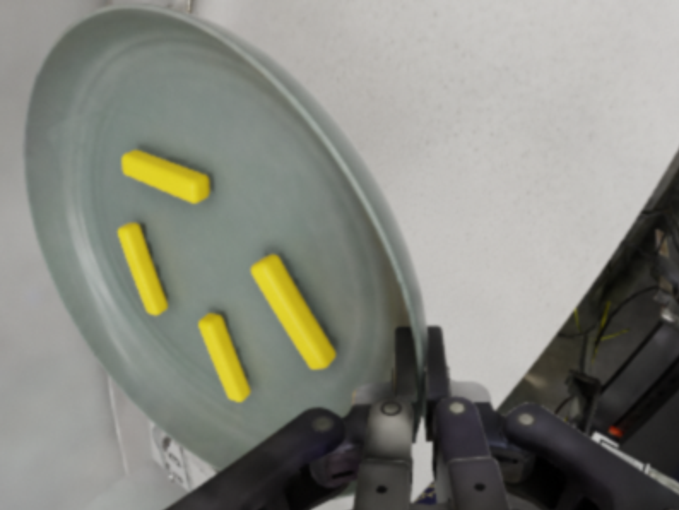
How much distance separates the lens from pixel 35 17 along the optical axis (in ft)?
1.421

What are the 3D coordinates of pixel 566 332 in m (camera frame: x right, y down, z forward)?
(0.693, 0.249, 1.352)

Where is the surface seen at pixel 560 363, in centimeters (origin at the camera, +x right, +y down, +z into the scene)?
(69.8, 36.0, 140.4)

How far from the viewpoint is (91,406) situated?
0.946 m

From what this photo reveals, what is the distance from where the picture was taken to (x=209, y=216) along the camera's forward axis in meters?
0.213

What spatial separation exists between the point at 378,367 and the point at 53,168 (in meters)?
0.213

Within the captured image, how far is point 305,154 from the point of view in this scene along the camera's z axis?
0.563 ft

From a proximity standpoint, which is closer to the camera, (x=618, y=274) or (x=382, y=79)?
(x=382, y=79)

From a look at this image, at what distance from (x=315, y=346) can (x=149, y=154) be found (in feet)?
0.379

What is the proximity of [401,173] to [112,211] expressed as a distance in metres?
0.304

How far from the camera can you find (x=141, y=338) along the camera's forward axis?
29.6 cm

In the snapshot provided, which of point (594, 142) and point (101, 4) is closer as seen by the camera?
point (594, 142)

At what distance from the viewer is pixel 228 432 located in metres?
0.278

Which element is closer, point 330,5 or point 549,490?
point 549,490

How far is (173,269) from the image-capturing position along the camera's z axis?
24.7 centimetres

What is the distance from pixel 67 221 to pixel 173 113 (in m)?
0.127

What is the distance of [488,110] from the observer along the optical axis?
0.407 meters
